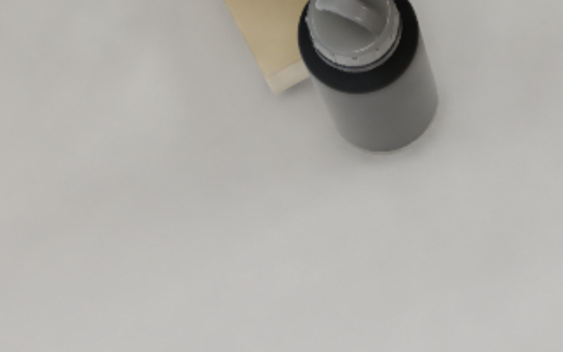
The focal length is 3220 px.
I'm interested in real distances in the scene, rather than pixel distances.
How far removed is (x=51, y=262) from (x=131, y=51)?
0.149 m

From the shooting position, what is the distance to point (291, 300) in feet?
6.839

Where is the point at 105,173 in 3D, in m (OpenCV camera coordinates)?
(-0.115, -0.002, 2.111)

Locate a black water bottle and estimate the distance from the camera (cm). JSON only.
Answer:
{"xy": [398, 94], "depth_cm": 192.4}

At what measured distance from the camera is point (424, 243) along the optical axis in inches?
81.98

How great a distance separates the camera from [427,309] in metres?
2.075

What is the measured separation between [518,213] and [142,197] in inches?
9.69

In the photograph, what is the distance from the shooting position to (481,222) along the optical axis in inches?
81.93

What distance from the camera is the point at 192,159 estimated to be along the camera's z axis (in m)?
2.107

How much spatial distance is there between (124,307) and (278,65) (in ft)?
0.625

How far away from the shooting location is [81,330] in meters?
2.095

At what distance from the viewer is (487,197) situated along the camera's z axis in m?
2.083

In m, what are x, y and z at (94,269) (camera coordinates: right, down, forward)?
(-0.121, 0.061, 2.101)

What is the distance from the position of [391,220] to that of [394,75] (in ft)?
0.736

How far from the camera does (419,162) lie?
6.862 feet
